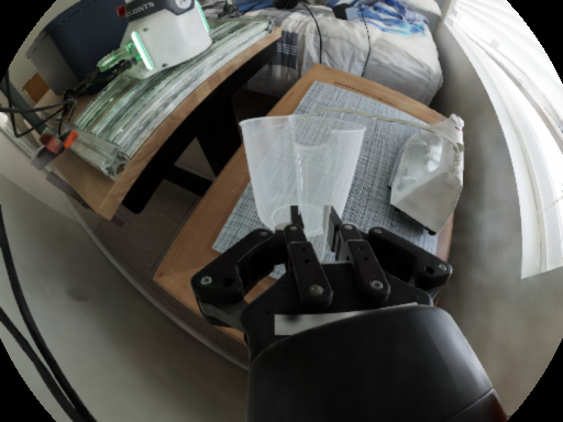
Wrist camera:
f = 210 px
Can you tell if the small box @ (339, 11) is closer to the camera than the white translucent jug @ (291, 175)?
No
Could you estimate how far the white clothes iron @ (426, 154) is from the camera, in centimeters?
Around 29.0 cm.
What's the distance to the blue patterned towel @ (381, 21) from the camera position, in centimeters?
About 64.2 cm from the camera.
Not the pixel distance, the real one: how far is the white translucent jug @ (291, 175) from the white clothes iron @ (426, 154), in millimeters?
Estimated: 265 mm.
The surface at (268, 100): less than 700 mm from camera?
No
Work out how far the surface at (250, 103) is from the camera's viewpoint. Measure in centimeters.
Depth: 130.3 cm.
